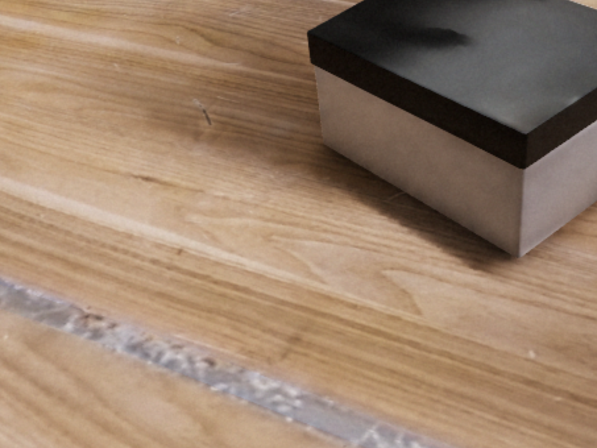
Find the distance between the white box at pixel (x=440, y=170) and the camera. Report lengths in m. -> ~0.545 m
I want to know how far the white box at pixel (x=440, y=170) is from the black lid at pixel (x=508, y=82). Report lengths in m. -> ~0.062 m
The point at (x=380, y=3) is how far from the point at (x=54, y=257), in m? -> ~0.248 m
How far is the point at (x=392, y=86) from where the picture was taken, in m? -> ~0.538 m
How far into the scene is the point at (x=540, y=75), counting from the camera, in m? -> ~0.512 m
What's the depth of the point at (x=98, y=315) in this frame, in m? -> ~0.533 m
